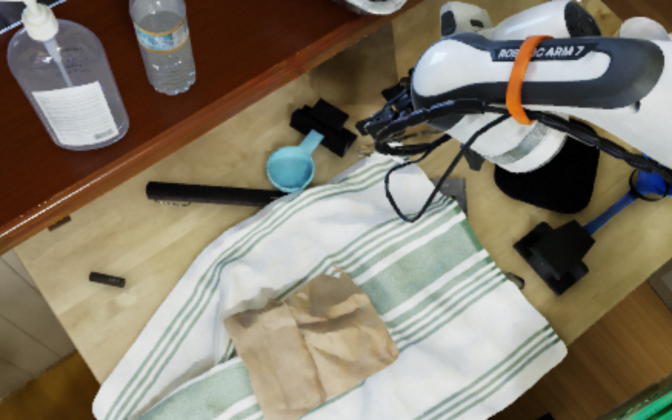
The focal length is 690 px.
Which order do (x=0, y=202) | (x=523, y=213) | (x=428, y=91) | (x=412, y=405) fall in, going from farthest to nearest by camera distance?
1. (x=523, y=213)
2. (x=412, y=405)
3. (x=0, y=202)
4. (x=428, y=91)

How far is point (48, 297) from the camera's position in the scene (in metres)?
0.958

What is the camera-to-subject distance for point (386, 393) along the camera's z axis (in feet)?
3.008

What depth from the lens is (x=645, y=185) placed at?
1107 millimetres

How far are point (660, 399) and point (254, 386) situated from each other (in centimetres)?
59.7

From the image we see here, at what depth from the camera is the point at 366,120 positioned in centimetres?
95.5

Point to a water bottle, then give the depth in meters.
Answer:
(160,37), 0.803 meters

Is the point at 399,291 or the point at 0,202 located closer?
the point at 0,202

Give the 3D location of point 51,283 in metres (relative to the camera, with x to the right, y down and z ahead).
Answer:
(-0.404, 0.105, 0.966)

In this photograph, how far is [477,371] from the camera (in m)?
0.965

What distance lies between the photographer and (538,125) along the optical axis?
0.708 meters

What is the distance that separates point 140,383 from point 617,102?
688mm

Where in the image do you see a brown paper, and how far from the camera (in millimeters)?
(299,373), 918 millimeters

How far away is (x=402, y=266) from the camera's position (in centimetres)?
101.0

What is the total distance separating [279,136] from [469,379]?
0.467 meters

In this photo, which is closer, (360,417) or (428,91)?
(428,91)

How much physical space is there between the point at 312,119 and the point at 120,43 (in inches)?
11.63

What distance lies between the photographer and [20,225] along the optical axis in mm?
835

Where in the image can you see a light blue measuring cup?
(299, 162)

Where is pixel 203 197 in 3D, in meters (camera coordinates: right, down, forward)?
(-0.196, -0.018, 1.016)

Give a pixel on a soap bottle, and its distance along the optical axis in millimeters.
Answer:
(93, 102), 782 millimeters
